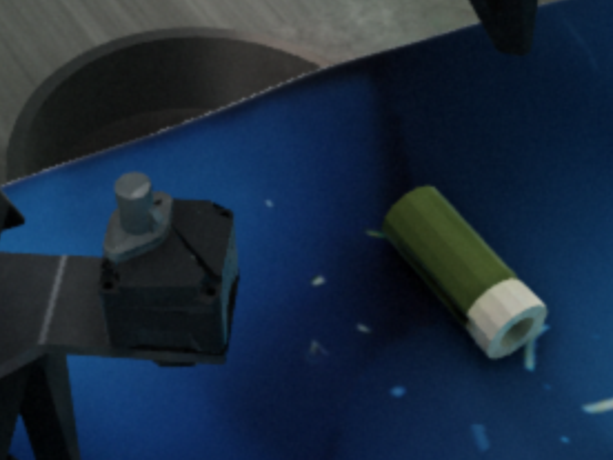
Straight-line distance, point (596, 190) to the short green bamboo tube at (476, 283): 10.1 centimeters.
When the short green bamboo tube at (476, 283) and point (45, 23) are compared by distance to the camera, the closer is the short green bamboo tube at (476, 283).
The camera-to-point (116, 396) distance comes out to 50.5 centimeters.
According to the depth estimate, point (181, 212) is 31.0 centimeters from the camera.
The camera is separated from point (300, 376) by 52.3 centimeters.
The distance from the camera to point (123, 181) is 29.8 centimeters.
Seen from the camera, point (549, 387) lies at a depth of 53.9 centimeters.
